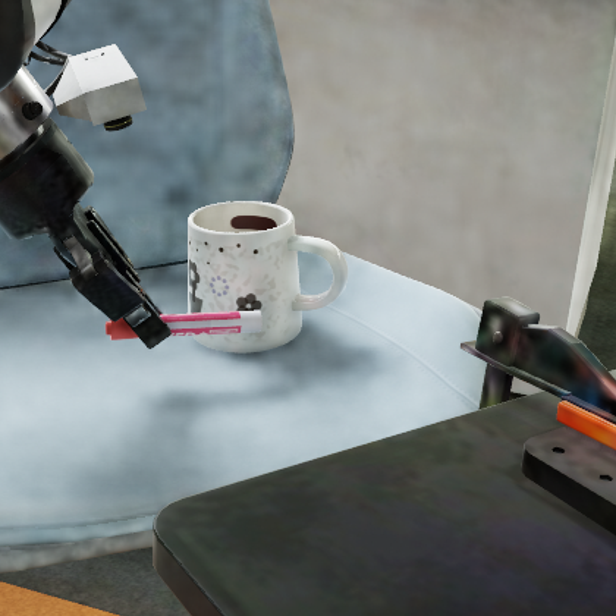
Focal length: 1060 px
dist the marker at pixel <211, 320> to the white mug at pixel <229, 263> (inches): 2.3
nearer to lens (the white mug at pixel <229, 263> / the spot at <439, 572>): spot at <439, 572>
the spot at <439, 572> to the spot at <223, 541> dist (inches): 3.1
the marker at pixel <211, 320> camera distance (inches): 31.7
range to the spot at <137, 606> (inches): 58.6
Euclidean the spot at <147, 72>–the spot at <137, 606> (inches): 31.4
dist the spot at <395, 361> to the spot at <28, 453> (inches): 11.8
